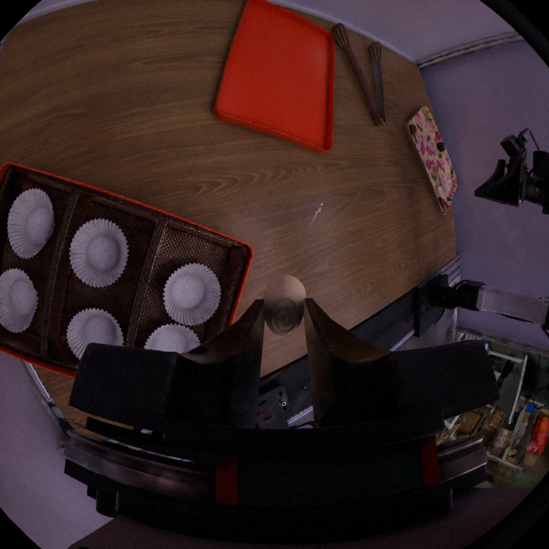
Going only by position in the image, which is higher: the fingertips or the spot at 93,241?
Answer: The spot at 93,241.
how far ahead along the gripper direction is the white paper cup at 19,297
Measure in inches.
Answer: Approx. 0.6 inches.
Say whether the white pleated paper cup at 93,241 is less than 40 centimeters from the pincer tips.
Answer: Yes.
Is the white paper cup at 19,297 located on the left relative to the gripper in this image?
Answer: Yes.
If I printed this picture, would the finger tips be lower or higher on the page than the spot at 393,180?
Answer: Lower.
